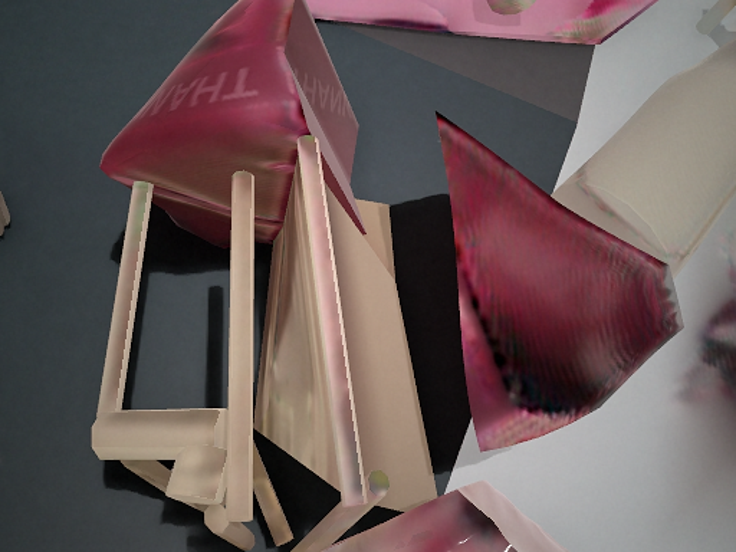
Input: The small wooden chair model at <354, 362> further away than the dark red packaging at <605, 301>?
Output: No
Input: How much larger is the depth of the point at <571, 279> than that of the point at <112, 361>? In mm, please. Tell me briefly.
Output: 47 millimetres farther.
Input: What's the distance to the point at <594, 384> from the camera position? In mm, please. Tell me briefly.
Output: Depth: 220 millimetres.
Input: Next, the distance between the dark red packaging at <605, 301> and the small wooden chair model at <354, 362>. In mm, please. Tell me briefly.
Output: Looks like 91 millimetres.
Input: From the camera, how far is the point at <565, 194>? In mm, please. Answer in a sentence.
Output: It's 280 millimetres away.
